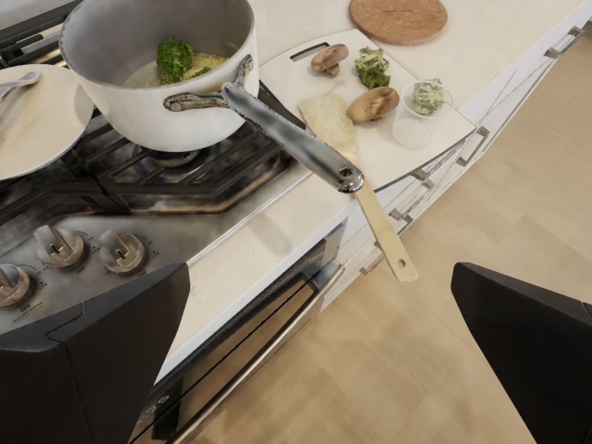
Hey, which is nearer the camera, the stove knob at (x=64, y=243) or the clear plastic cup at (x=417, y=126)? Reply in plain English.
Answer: The closer one is the stove knob.
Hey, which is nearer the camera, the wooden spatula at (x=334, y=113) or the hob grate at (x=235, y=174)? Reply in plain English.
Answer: The closer one is the hob grate.
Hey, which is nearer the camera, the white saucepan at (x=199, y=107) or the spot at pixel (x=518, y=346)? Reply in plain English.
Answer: The closer one is the spot at pixel (x=518, y=346).
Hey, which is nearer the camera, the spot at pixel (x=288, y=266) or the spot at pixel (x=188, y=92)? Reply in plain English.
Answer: The closer one is the spot at pixel (x=188, y=92).
